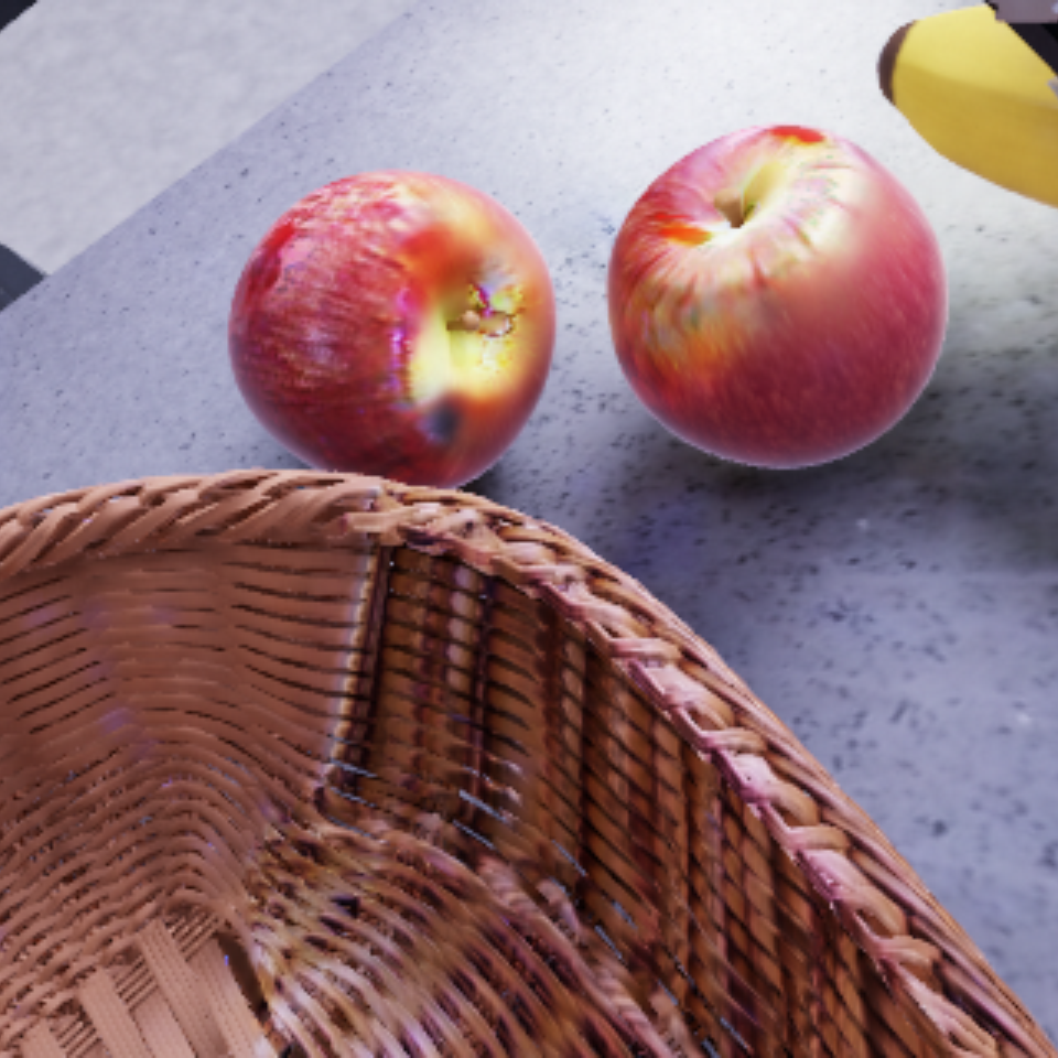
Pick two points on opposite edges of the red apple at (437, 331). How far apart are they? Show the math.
True size: about 7.6 cm
Edge pixels: (231, 300), (555, 350)
Apparent size = sqrt((555 - 231)^2 + (350 - 300)^2) = 328 px
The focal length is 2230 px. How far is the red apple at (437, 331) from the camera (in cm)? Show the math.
Distance = focal length * true size / apparent size = 2230 * 7.6 / 328 = 51.7 cm
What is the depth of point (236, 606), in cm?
48.2
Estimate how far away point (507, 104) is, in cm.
61.5
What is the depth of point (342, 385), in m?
0.492
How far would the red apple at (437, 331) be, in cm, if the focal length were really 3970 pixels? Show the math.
Distance = focal length * true size / apparent size = 3970 * 7.6 / 328 = 92.0 cm
